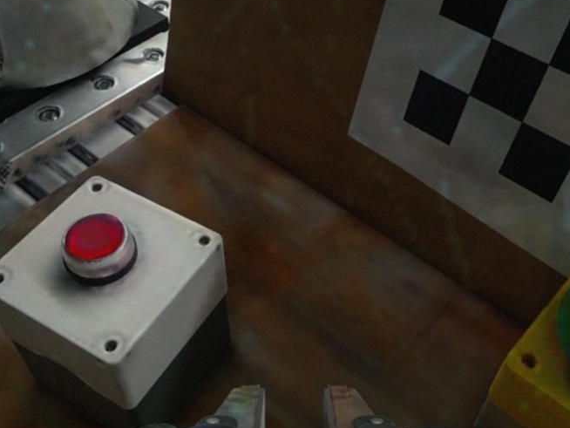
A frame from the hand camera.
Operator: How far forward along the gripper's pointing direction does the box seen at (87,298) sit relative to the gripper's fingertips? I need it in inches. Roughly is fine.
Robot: Roughly 3 inches
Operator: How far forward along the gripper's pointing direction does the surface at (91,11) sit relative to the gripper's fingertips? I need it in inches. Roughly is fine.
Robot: Roughly 11 inches
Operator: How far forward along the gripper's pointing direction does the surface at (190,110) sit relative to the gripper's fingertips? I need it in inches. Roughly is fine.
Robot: Roughly 11 inches
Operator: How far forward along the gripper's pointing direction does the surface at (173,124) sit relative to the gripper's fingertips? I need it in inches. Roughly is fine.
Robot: Roughly 11 inches
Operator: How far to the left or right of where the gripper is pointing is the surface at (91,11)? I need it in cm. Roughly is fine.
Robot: Left: 13 centimetres
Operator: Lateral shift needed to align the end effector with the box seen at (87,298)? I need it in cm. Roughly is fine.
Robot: Left: 8 centimetres
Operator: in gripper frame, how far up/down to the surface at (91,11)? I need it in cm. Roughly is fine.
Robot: Up: 17 centimetres
